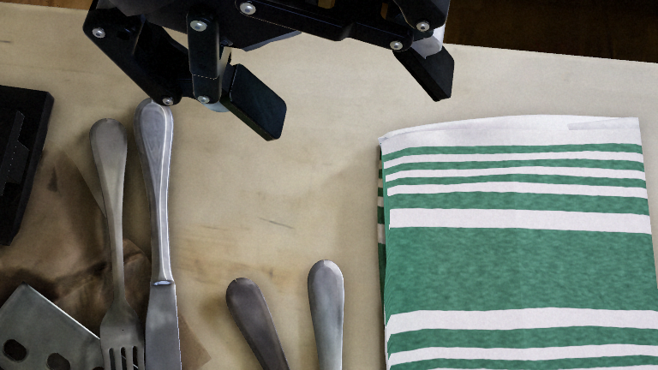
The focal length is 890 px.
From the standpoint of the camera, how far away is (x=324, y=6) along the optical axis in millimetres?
1583

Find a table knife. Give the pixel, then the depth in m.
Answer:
(164,326), 0.535 m

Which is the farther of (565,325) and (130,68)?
(565,325)

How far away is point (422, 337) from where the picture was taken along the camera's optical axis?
517mm

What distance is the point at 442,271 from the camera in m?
0.527

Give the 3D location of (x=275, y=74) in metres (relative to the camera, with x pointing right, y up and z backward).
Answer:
(-0.035, 0.072, -0.584)

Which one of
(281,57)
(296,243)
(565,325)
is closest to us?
(565,325)

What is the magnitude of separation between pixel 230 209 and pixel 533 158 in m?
0.189

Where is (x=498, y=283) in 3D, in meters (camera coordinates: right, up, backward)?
(0.099, -0.058, -0.522)

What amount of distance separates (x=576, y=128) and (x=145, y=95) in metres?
0.276

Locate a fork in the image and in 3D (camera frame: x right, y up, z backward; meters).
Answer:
(107, 142), at (-0.141, 0.027, -0.568)

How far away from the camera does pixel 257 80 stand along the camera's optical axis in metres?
0.420

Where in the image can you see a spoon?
[240, 293]

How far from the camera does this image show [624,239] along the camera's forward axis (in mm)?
532

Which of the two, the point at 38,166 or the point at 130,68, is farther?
the point at 38,166

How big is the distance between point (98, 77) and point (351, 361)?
0.817ft

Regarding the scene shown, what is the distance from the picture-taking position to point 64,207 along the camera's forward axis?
562 millimetres

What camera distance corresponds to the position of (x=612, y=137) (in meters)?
0.550

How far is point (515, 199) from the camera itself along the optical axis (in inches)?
21.10
